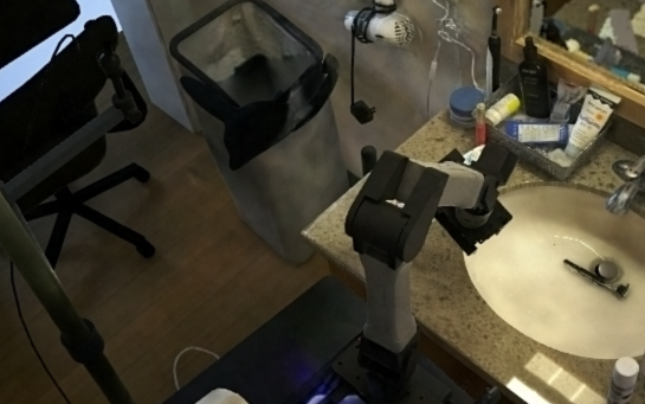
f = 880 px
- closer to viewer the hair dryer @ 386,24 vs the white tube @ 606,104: The white tube.
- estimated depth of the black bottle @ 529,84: 5.7 ft.
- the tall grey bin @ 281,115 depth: 7.3 ft.
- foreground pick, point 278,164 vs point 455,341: Point 455,341.
